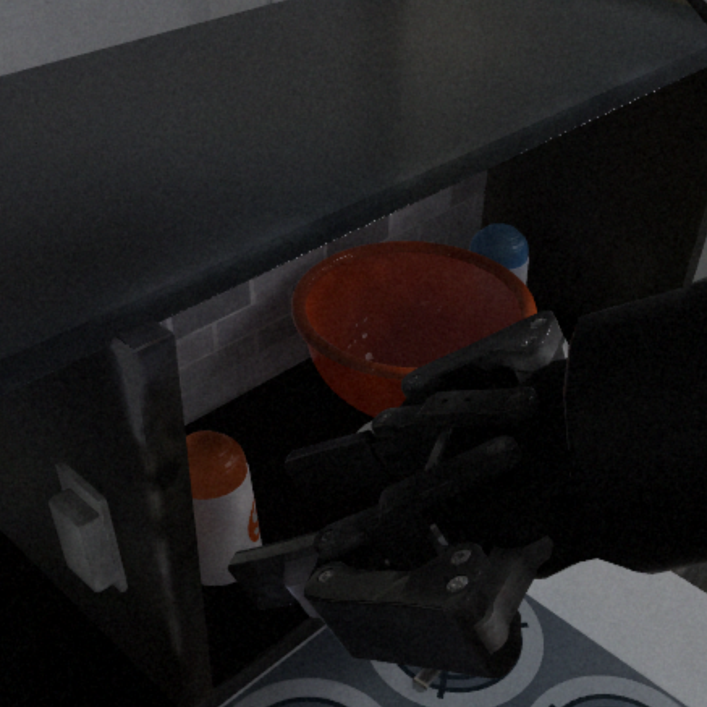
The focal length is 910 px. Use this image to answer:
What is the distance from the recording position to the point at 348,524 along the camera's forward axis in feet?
0.87

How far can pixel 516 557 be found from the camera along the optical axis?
22.6cm

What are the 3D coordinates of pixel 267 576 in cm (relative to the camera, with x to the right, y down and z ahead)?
(-2.7, 7.3, 28.4)

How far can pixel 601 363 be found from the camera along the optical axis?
0.23 m

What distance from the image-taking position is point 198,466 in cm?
31.6

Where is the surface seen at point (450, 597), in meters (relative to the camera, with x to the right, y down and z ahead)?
(0.024, 0.059, 0.211)

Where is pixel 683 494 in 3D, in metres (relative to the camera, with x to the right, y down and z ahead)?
(0.078, 0.034, 0.209)

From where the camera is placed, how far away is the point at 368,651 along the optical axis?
24.5 centimetres

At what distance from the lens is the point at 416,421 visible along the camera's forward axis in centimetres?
29.4

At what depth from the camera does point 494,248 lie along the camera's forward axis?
1.466 ft

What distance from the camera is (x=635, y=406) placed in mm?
214

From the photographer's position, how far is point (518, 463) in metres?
0.25
